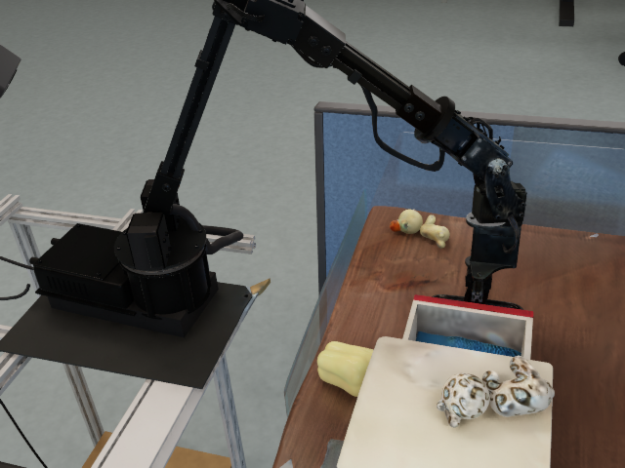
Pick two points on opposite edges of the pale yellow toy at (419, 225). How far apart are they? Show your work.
Actual size ≈ 7.1 cm
Opposite edges: (398, 218), (449, 236)
Apparent size = √((449 − 398)² + (236 − 218)²) = 54 px
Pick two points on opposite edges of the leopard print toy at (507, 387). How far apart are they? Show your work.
Actual size ≈ 8.5 cm
Opposite edges: (439, 400), (546, 380)
Apparent size = √((546 − 439)² + (400 − 380)²) = 109 px
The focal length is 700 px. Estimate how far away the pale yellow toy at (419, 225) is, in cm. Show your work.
Distance from the camera = focal length × actual size ÷ apparent size = 700 × 7.1 ÷ 54 = 92.0 cm
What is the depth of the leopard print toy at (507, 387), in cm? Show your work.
Distance from the camera = focal length × actual size ÷ apparent size = 700 × 8.5 ÷ 109 = 54.6 cm
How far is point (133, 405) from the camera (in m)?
0.710
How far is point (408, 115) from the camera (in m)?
0.648
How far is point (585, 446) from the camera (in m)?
0.644
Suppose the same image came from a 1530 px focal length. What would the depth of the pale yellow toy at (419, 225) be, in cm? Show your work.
Distance from the camera = focal length × actual size ÷ apparent size = 1530 × 7.1 ÷ 54 = 201.2 cm
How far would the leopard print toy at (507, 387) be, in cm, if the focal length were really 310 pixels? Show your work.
Distance from the camera = focal length × actual size ÷ apparent size = 310 × 8.5 ÷ 109 = 24.2 cm
